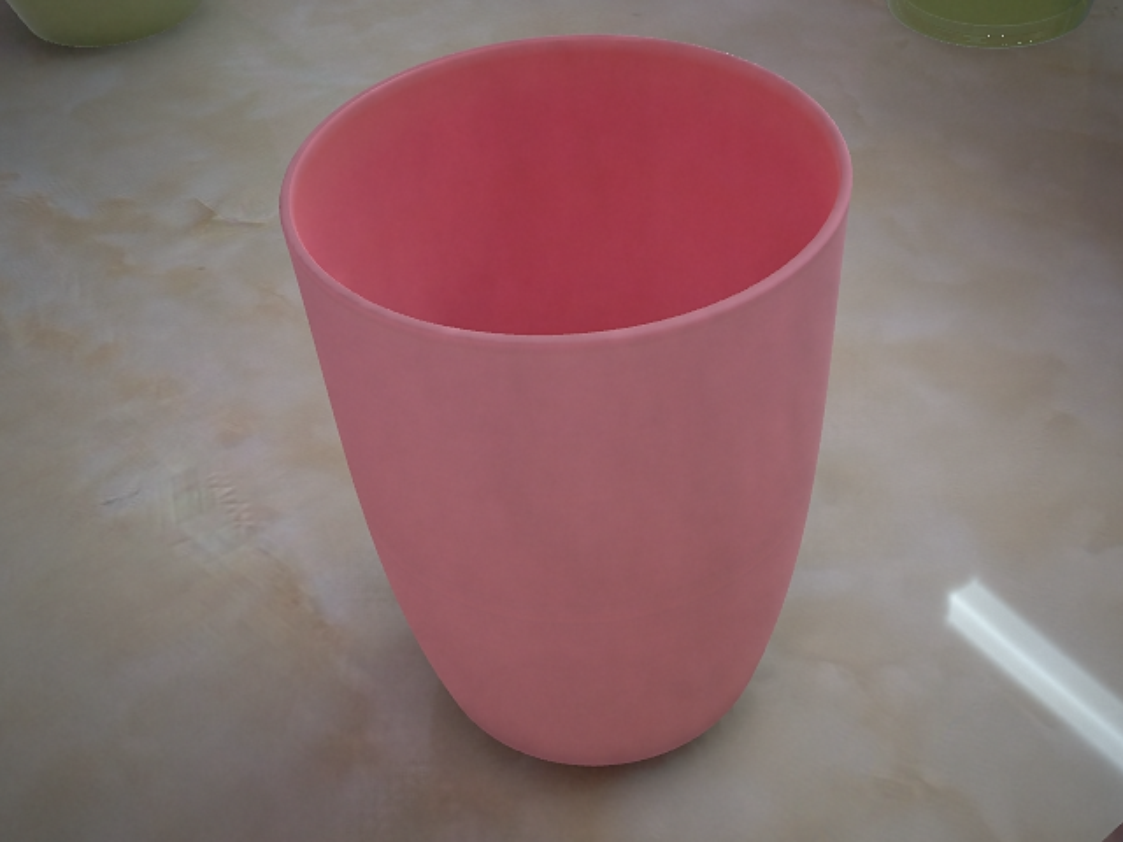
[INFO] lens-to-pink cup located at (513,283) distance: 25.8 cm
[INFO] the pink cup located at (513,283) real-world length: 11.4 cm
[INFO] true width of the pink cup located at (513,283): 7.1 cm
